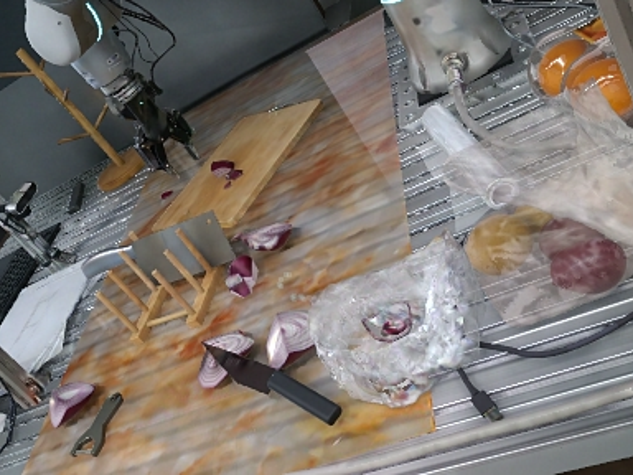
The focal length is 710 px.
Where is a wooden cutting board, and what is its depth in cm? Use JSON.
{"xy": [253, 152], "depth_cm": 132.8}
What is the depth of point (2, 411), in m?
1.166
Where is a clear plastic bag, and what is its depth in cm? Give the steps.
Position in the image: (436, 286)
Opposite edges: (325, 366), (481, 290)
Span in the image = sqrt((481 - 325)^2 + (366 - 290)^2) = 174 px
Physical span: about 17.5 cm
Distance = focal length * physical span / span in the image = 710 * 17.5 / 174 = 71.4 cm
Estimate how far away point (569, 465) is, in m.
0.588
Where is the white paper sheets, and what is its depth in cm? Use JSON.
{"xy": [27, 330], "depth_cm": 131.9}
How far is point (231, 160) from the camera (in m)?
1.357
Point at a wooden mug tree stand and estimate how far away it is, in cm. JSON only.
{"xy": [121, 167], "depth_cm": 172.1}
